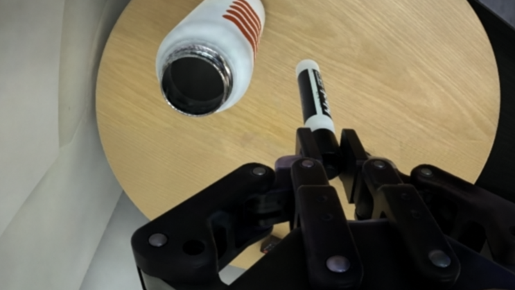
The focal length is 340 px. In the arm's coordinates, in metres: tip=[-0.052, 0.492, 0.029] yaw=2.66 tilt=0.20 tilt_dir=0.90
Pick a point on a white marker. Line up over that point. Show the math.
White marker: at (309, 69)
Going straight down, the gripper lands at: (313, 70)
Gap right in the picture ≈ -0.004 m
Gap up in the picture ≈ 0.006 m
Picture right, in the arm's axes = (cos(yaw), sin(yaw)) = (cos(2.66), sin(2.66)) = (-0.886, 0.463)
Picture up, in the arm's axes = (-sin(yaw), cos(yaw)) = (-0.463, -0.886)
Move = gap right × picture right + gap up × picture up = -0.004 × (-0.886, 0.463) + 0.006 × (-0.463, -0.886) = (0.001, -0.007) m
New position = tip + move = (-0.052, 0.492) + (0.001, -0.007) = (-0.051, 0.485) m
Distance to move = √(0.001² + (-0.007)²) = 0.007 m
Lined up before the move (within 0.02 m)? 0.007 < 0.02, so yes
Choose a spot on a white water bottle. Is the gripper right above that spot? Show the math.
White water bottle: at (199, 78)
Going straight down, the gripper lands at: (313, 70)
Gap right in the picture ≈ -0.115 m
Gap up in the picture ≈ -0.058 m
Picture right, in the arm's axes = (cos(yaw), sin(yaw)) = (cos(2.66), sin(2.66)) = (-0.886, 0.463)
Picture up, in the arm's axes = (-sin(yaw), cos(yaw)) = (-0.463, -0.886)
Move = gap right × picture right + gap up × picture up = -0.115 × (-0.886, 0.463) + (-0.058) × (-0.463, -0.886) = (0.129, -0.002) m
New position = tip + move = (-0.052, 0.492) + (0.129, -0.002) = (0.077, 0.490) m
Distance to move = √(0.129² + (-0.002)²) = 0.129 m
Lined up (within 0.02 m)? 0.129 ≥ 0.02, so no
